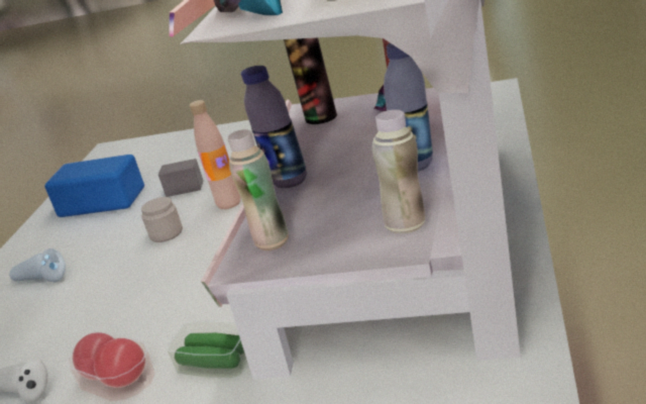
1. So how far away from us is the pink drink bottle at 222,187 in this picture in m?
1.65 m
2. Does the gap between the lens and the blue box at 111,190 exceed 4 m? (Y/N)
N
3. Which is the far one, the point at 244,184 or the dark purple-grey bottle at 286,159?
The dark purple-grey bottle at 286,159
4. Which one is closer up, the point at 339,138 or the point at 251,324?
The point at 251,324
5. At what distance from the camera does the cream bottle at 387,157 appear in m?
1.06 m
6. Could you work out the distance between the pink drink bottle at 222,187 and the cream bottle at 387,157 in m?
0.66 m
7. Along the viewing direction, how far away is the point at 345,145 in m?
1.43 m
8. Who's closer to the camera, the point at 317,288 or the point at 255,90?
The point at 317,288
